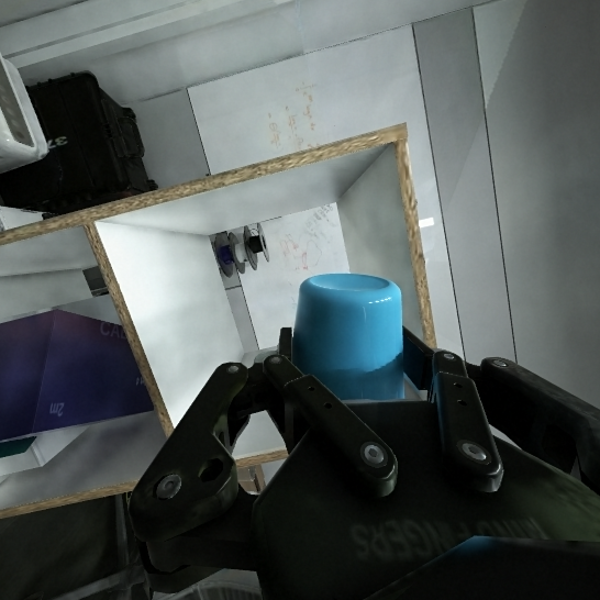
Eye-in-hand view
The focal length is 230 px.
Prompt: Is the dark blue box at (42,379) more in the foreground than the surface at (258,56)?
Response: yes

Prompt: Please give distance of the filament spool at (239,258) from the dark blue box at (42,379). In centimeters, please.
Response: around 88.6 cm

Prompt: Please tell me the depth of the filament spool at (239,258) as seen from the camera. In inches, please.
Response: around 42.9 in

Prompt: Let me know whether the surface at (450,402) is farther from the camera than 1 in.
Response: yes

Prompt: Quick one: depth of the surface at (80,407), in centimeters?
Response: around 28.7 cm

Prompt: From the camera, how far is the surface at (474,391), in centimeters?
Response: around 8.1 cm

